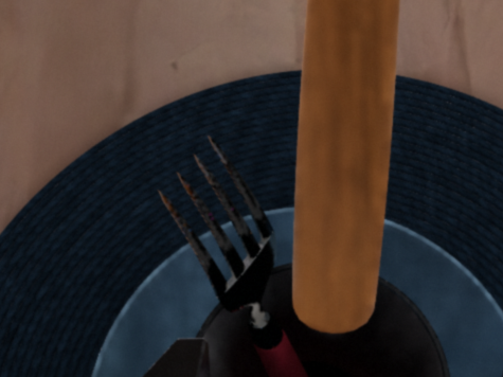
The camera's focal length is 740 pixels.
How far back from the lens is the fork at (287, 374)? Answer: 26 cm
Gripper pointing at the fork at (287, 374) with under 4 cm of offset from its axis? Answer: nope
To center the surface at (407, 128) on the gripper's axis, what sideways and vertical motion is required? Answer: right by 5 cm and down by 8 cm
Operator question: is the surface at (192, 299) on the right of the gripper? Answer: nope
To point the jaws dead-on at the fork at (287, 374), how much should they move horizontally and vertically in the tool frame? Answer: left by 1 cm and down by 11 cm
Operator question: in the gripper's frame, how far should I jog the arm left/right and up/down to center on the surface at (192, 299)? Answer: left by 5 cm and down by 12 cm
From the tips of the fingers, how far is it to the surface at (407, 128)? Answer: 30 cm
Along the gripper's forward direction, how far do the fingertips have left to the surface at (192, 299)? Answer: 19 cm
